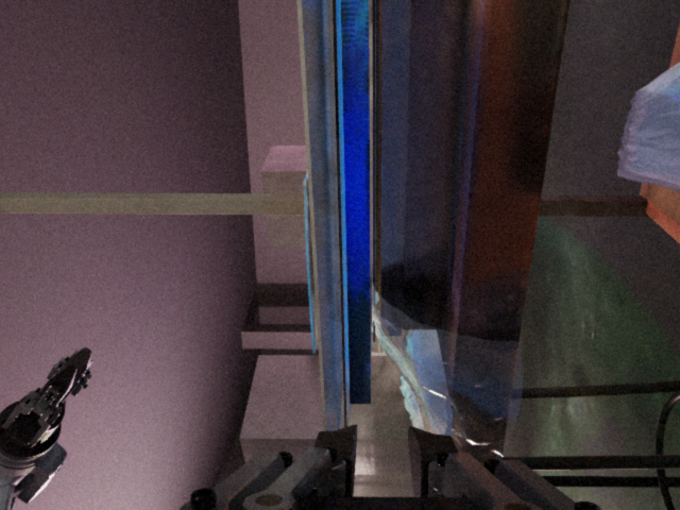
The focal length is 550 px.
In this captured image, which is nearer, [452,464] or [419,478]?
[452,464]

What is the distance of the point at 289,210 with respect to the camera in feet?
4.529

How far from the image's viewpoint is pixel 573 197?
4.407 ft

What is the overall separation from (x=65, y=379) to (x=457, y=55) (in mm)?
463

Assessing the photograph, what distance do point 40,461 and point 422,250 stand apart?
0.568 metres

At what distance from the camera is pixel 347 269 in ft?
0.812

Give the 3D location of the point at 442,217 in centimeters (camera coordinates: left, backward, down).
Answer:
(-6.9, -36.7, -2.5)

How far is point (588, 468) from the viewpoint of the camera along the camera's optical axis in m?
0.883

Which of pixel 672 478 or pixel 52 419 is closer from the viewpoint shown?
pixel 52 419

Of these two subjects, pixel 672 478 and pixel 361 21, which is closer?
pixel 361 21

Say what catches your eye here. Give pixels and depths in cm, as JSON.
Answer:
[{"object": "black round stool", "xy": [563, 462], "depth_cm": 88.6}]

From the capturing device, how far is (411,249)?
37.9 cm

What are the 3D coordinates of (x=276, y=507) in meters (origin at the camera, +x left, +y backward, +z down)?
(0.013, -0.113, 0.052)

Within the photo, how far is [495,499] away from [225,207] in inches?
51.99

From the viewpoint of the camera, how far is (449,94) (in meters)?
0.330

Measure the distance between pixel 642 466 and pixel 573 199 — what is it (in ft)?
2.191

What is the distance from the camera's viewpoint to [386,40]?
1.043 feet

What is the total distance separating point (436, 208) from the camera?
0.364 meters
